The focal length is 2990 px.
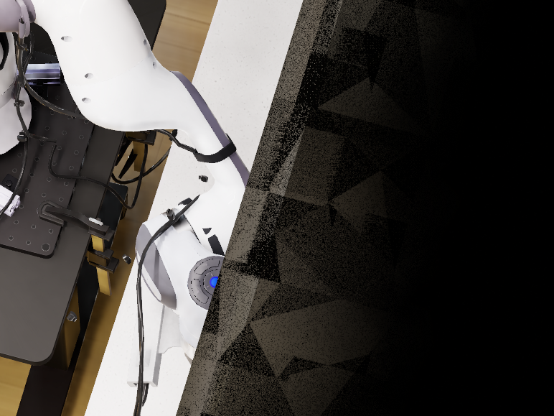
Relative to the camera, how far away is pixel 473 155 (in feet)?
7.359

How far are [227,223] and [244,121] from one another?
59.0cm

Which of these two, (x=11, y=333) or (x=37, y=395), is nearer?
(x=11, y=333)

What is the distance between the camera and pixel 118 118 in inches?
141.07

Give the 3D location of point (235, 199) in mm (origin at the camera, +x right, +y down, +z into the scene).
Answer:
(-52, -11, 3680)

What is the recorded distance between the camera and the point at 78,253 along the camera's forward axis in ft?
13.806

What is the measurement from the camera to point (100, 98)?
11.706 ft

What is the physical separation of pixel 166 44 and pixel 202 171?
1.076 meters

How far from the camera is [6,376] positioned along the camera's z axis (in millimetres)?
4989

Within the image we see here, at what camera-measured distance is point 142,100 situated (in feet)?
11.751

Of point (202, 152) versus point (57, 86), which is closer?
point (202, 152)

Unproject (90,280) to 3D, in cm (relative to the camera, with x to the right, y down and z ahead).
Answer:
(-31.1, 12.1, 498.2)

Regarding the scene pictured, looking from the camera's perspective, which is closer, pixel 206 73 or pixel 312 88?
pixel 312 88

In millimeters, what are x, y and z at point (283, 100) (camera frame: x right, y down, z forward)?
(5, -84, 2359)

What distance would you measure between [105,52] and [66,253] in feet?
2.341

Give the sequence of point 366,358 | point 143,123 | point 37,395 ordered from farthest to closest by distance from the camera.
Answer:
point 37,395 > point 143,123 > point 366,358

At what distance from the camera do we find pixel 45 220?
421.1cm

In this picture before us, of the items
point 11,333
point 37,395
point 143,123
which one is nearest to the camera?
point 143,123

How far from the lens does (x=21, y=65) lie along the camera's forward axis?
3.634 metres

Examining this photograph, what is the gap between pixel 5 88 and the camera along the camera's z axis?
4084 mm

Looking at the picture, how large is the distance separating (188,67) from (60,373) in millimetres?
646

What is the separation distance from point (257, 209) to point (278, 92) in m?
0.134

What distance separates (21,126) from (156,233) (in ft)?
2.037
